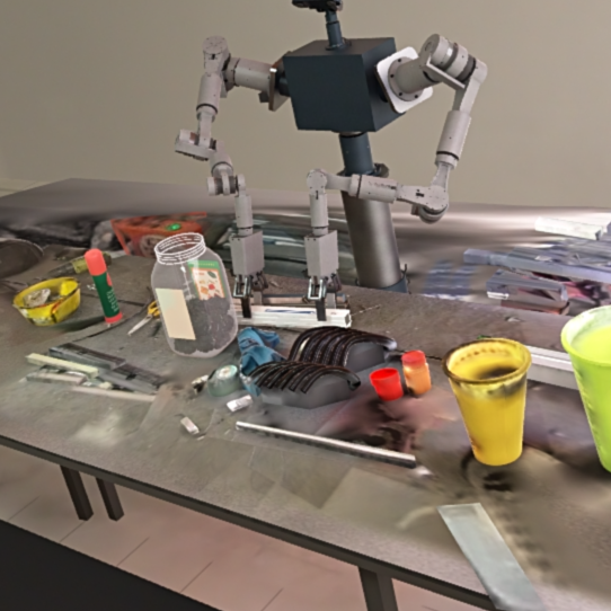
Q: For this image, is the yellow container at <495, 379> less than 8.3 ft away from the camera?
A: Yes.
Q: How much distance separates the camera from the clear plastic jar at <192, 307> (feet)?
A: 7.9 ft.
Q: how far is it the grey rectangular strip at <494, 577> to the yellow container at <495, 379>
I need it in feet.
A: 1.1 ft.
Q: the grey rectangular strip at <494, 577> further from lens than the grey rod at <399, 460>
A: No.
Q: Measure how far the grey rod at <399, 460> and the spot at <338, 380> are from each other. I need it in feet.
A: 1.0 ft.
Q: Find the depth of the spot at <338, 380>. I need it in feet.
A: 7.2 ft.
Q: I want to know how far the clear plastic jar at <192, 307> is from the spot at <476, 81>. I need it in feet.
A: 2.9 ft.
Q: i need the depth for the spot at <341, 341>
I need it in feet.
A: 7.5 ft.
